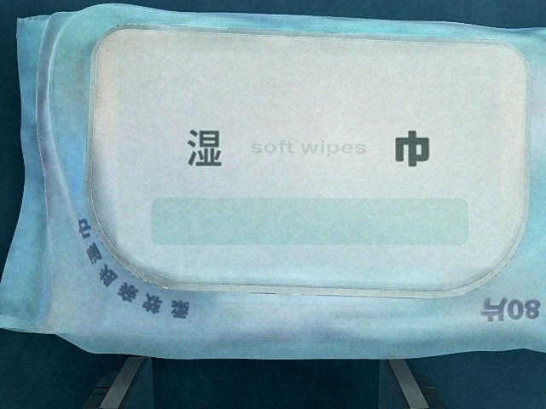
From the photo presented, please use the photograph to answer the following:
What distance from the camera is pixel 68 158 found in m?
0.169

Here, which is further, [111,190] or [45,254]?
[45,254]

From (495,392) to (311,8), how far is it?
0.160 metres

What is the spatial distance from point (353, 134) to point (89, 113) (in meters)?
0.070

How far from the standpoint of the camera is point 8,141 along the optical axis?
241 mm

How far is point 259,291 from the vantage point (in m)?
0.165

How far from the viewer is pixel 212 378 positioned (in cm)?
23.1

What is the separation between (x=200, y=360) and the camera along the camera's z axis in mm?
231

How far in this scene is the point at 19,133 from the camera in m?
0.241

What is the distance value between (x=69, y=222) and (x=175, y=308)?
0.130 ft

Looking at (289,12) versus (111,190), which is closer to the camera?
(111,190)

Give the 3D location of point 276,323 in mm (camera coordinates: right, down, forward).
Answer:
(1, 32, 169)

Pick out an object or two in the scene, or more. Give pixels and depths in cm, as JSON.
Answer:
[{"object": "light blue wipes pack", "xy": [406, 250], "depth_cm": 16.3}]

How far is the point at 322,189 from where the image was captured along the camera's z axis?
163 millimetres

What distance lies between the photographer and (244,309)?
0.169 m

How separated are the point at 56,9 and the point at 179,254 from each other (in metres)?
0.138

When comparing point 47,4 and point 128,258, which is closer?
point 128,258

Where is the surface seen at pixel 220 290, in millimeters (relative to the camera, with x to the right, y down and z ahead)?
(-14, 22, 164)
